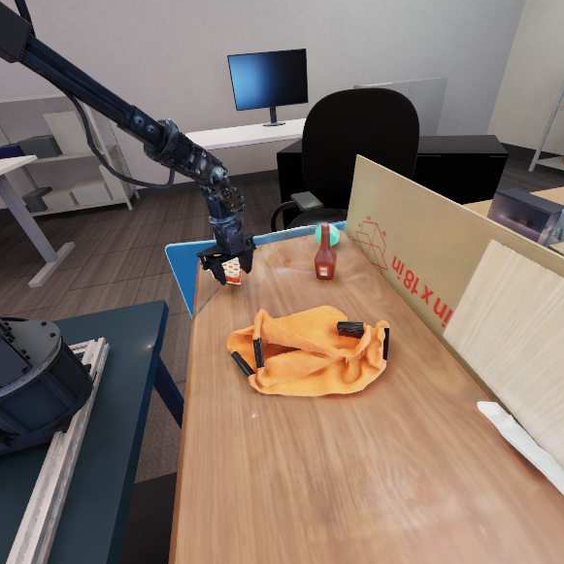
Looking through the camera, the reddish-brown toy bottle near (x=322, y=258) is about 49 centimetres away.
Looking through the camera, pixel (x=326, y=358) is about 35 centimetres away.
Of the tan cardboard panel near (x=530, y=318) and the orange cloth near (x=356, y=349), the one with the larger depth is the orange cloth.
